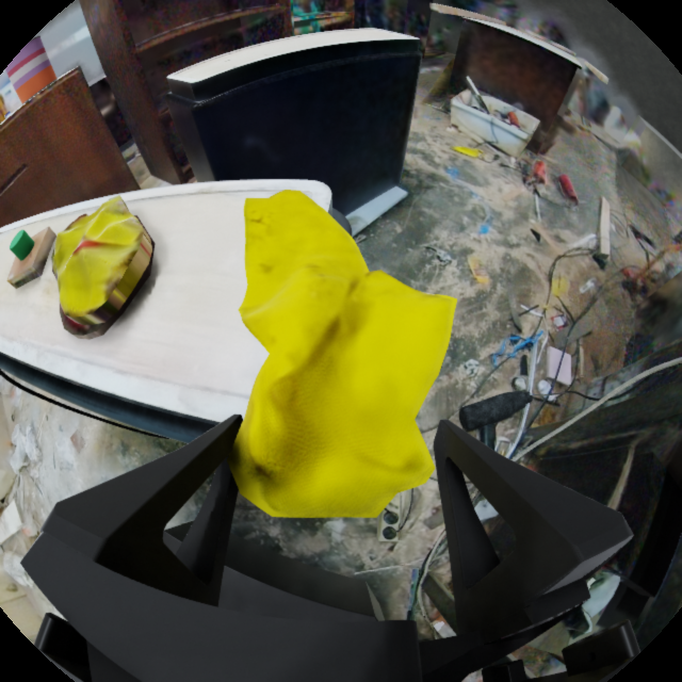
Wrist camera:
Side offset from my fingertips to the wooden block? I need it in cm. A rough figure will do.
left 35 cm
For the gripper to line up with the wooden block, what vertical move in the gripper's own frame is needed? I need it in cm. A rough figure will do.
up 9 cm
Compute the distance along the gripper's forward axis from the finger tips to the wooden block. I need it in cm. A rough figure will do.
15 cm
